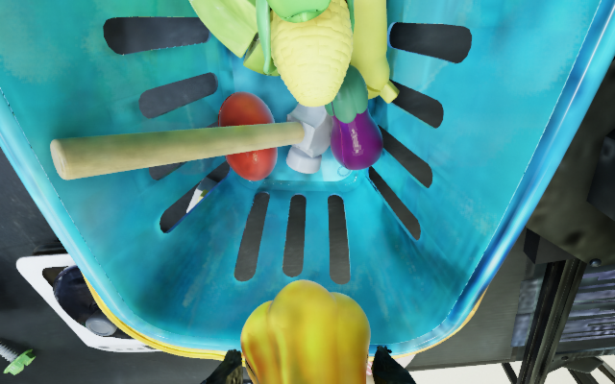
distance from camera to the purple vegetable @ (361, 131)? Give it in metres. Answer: 0.172 metres or so.
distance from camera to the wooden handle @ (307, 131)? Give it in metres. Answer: 0.186 metres or so.
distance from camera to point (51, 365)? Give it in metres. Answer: 0.434 metres or so.
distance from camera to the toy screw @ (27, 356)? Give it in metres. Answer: 0.395 metres or so.
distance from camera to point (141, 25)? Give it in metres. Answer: 0.190 metres or so.
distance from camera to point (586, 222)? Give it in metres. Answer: 0.220 metres or so.
